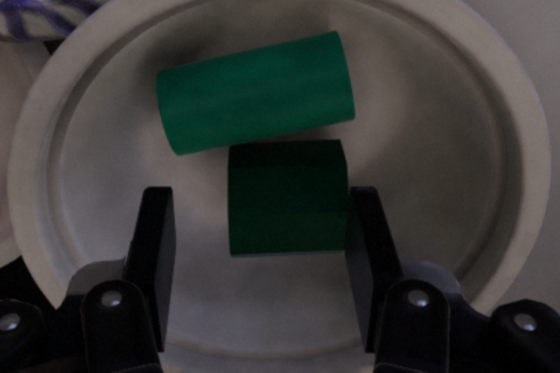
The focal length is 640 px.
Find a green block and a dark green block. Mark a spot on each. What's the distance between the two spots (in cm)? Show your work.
Green block: pixel (269, 103), depth: about 19.2 cm
Dark green block: pixel (266, 187), depth: about 20.3 cm
Difference in the image plane: about 2.6 cm
Depth difference = 20.3 - 19.2 = 1.1 cm
Straight-line distance = sqrt(difference in the image plane^2 + depth difference^2) = sqrt(2.6^2 + 1.1^2) = 2.8 cm
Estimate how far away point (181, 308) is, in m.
0.227
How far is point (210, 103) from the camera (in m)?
0.193
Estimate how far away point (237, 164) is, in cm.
20.7
